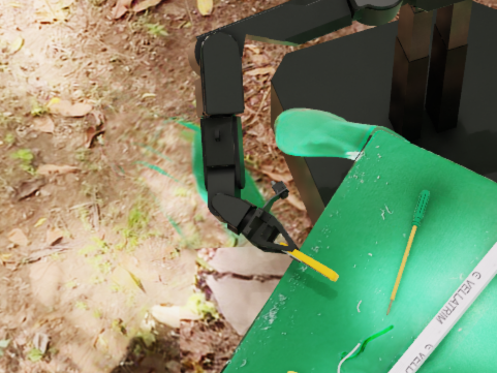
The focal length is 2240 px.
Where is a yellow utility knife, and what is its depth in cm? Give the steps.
Position in the image: (300, 257)
Edge pixels: (290, 252), (337, 278)
Apparent size = √((337 − 290)² + (278 − 252)²) = 54 px
True size ≈ 10.9 cm
Depth = focal length × true size ÷ apparent size = 2240 × 10.9 ÷ 54 = 452.1 cm
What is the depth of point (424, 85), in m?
5.178
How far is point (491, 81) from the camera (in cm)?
545.6
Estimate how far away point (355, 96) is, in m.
5.449
